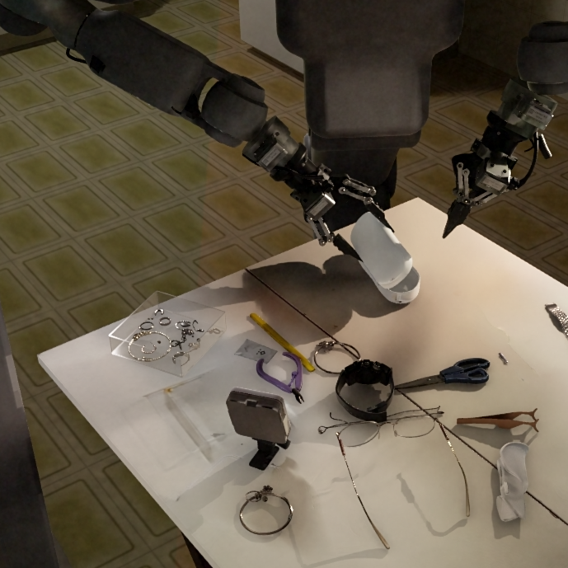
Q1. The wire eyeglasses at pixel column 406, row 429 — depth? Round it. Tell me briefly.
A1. Roughly 4 feet.

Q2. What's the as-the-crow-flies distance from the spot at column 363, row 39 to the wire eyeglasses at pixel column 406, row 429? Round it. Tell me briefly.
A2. ~2 feet

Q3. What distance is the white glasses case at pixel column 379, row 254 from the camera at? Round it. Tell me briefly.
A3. Approximately 5 feet.

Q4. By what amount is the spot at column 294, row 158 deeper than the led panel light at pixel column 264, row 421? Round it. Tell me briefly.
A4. 1 foot more distance.

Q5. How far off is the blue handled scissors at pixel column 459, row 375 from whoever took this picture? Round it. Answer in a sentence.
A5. It's 5 feet away.

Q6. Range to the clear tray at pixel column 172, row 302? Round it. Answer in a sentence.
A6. That's 5 feet.

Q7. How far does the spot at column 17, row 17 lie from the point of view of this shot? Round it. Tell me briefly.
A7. 5 feet.

